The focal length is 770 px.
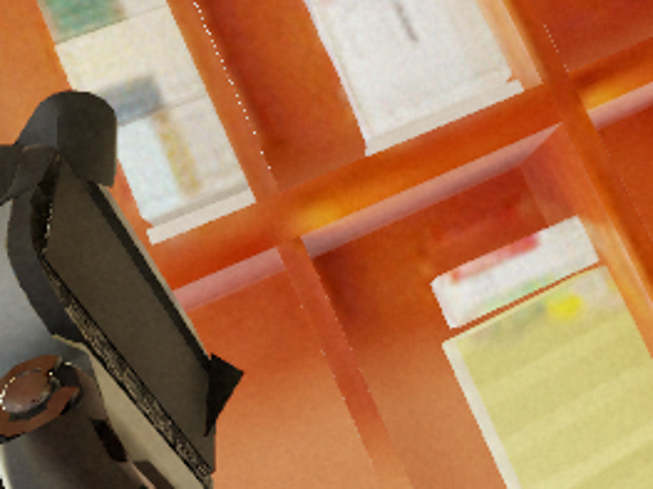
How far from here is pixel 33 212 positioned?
0.10 m

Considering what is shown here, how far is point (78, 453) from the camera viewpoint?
0.255ft

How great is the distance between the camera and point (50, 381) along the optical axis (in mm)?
84

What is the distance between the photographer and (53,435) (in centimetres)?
7.9

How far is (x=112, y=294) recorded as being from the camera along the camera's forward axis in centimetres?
10.8

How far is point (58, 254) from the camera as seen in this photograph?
0.10 meters

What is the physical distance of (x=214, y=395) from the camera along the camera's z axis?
0.439ft
